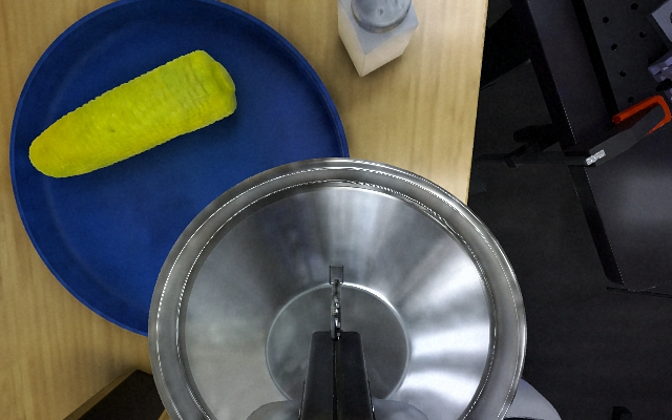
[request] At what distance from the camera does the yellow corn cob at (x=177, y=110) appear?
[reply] 8.0 in
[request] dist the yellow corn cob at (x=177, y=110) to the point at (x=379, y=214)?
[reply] 6.4 in
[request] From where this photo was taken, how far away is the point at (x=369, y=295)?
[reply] 4.0 in
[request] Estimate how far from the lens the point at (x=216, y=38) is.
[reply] 9.1 in
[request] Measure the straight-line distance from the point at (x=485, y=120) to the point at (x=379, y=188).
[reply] 41.6 in
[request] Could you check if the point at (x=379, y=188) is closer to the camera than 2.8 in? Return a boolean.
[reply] false
